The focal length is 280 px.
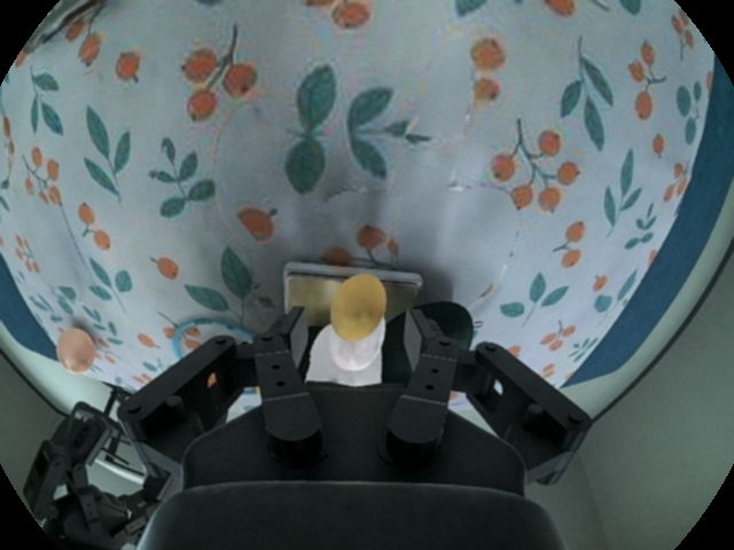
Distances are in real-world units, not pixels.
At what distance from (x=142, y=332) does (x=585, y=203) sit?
463 millimetres

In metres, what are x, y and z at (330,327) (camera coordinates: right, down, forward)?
(-0.025, 0.036, 0.193)

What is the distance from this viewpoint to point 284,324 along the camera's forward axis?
0.122m

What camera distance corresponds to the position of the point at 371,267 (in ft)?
0.703

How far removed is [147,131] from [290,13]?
0.393ft

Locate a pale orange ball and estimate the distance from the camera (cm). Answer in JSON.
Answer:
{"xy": [80, 347], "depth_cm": 22.4}

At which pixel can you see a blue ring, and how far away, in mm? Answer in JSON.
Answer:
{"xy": [226, 323], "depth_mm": 239}

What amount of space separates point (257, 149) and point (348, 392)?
0.489 ft

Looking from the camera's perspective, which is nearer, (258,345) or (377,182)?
(258,345)

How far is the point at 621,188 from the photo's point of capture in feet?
0.577

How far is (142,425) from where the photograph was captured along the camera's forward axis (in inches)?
2.03

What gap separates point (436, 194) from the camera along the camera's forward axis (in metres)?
0.181

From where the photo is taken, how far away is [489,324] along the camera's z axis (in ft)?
0.869

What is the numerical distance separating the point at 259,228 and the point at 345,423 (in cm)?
15.8

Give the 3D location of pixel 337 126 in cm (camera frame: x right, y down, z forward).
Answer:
(-1.7, -8.7, 15.1)

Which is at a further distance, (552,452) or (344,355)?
(344,355)

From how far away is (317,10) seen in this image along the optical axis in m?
0.107

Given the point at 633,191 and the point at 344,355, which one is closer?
the point at 344,355

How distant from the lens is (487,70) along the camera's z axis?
0.426 ft
